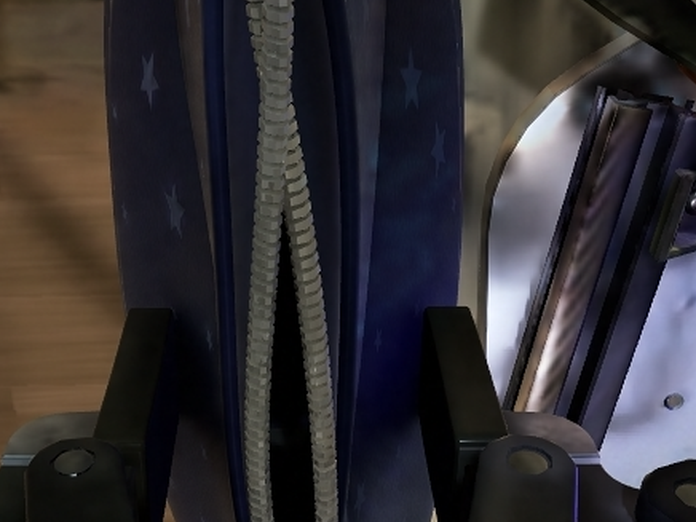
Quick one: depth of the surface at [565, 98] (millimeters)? Approximately 310 millimeters.
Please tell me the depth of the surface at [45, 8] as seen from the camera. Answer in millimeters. Approximately 1035 millimeters.
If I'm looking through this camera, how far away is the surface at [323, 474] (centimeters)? Approximately 11.4 centimeters.
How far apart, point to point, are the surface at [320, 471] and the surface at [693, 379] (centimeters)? Approximately 27.3 centimeters.
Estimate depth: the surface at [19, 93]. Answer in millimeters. Approximately 1073 millimeters.
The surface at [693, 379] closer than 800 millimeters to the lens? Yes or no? Yes.
